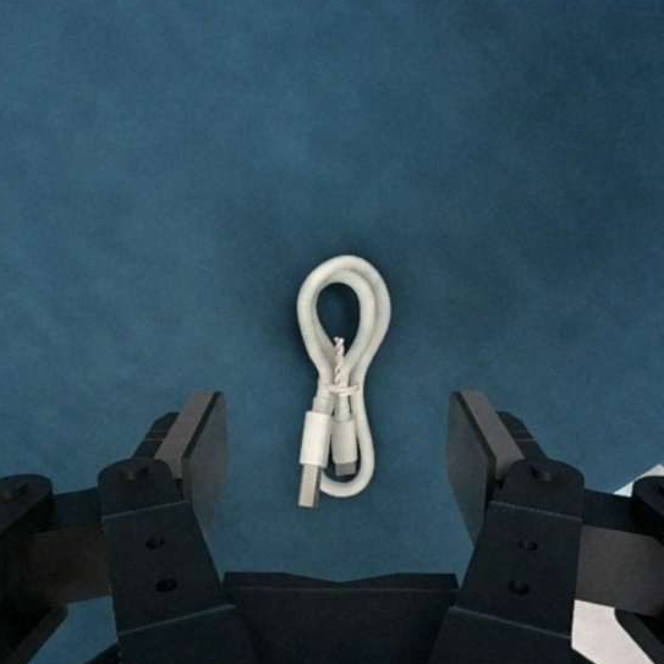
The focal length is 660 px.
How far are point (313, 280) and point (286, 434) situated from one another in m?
0.056

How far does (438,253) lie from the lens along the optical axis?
0.200m

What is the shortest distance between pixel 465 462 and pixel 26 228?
0.146 metres

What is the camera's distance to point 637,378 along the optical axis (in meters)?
0.210

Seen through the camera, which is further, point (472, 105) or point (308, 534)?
point (308, 534)

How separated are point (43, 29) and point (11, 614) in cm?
15.4

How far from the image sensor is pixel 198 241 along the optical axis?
199mm

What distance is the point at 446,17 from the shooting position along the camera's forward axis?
183mm

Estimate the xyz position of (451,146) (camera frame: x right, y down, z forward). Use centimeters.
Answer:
(3.4, -5.3, 19.2)

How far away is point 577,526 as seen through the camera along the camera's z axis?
0.087 metres

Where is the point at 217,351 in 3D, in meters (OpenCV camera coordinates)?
(-0.036, 0.006, 0.208)

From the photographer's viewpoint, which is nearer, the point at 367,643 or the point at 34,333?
the point at 367,643

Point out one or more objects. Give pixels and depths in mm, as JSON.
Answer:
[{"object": "white coiled cable", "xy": [369, 333], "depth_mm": 187}]

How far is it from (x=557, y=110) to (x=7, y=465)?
0.205m

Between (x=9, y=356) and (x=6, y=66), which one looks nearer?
(x=6, y=66)

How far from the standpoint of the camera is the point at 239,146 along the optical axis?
192 mm

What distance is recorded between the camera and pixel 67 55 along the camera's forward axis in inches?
7.30

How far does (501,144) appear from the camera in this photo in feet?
0.629
